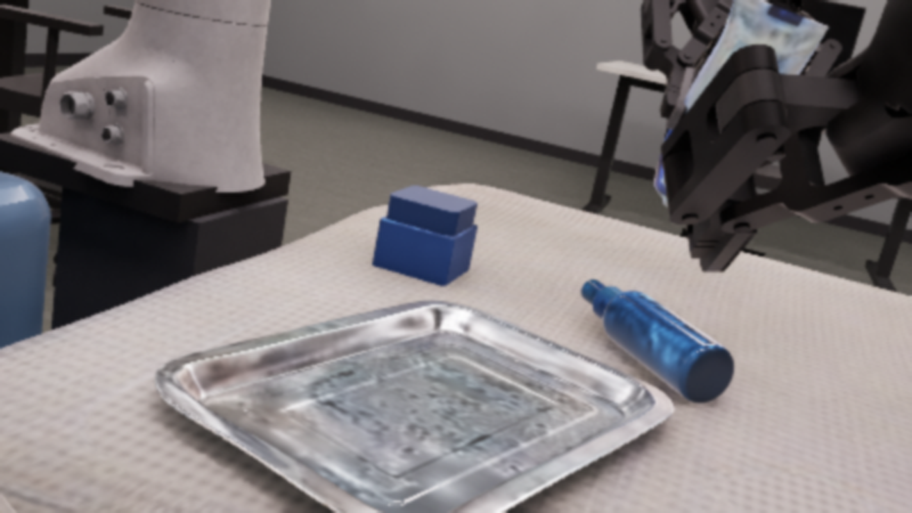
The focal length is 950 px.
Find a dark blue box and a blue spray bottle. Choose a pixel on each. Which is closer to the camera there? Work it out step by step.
Dark blue box: at (426, 250), depth ≈ 72.7 cm
Blue spray bottle: at (686, 371), depth ≈ 58.5 cm
Compare the depths: 58.5 < 72.7
Answer: blue spray bottle
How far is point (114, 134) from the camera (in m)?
0.781
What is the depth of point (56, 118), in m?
0.827
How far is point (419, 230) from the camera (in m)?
0.726
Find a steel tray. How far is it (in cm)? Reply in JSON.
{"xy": [355, 439], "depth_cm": 46.4}
